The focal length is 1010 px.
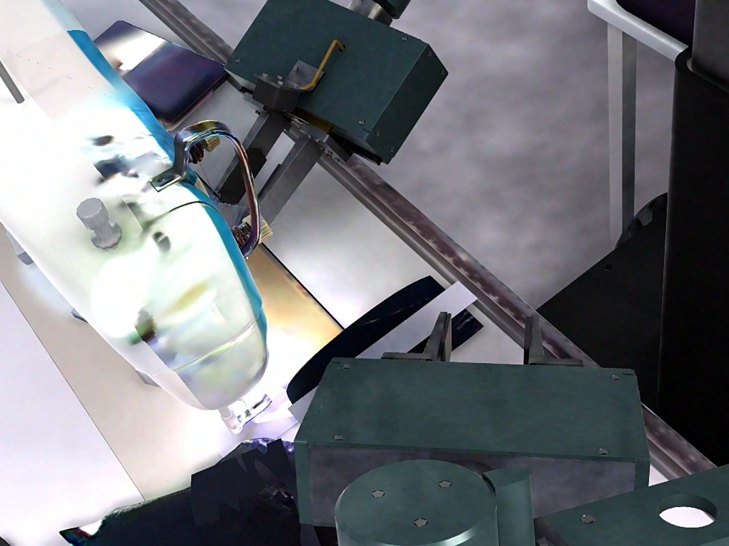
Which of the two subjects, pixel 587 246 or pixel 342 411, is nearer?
pixel 342 411

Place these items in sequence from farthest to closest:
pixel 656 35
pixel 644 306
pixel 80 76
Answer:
pixel 644 306, pixel 656 35, pixel 80 76

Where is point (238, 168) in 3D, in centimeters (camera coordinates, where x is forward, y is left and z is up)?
(76.2, 9.5, 7.9)

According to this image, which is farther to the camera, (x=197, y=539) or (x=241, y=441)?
(x=241, y=441)

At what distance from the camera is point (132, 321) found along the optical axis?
1.738 ft

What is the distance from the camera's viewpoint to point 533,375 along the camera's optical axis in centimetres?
48.8

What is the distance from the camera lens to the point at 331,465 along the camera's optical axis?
0.44 m

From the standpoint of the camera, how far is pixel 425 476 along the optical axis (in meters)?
0.30

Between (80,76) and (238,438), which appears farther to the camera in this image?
(238,438)

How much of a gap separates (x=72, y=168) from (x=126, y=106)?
5.3 centimetres

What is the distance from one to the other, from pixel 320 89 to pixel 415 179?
1.09m

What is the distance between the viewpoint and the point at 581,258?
1.65 m

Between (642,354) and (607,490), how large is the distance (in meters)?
0.83

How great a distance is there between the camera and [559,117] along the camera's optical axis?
6.046ft

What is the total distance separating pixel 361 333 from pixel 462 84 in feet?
4.28

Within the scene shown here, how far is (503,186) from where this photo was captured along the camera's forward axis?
1770mm

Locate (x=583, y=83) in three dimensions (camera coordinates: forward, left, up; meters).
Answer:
(1.881, -0.407, 0.352)

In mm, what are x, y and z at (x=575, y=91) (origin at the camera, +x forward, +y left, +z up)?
(1874, -391, 337)

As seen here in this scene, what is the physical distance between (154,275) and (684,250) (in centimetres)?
53.1

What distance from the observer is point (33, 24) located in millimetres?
651

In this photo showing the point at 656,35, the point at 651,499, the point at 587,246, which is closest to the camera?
the point at 651,499

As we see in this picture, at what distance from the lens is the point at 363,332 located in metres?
0.72

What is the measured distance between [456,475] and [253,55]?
1.781ft
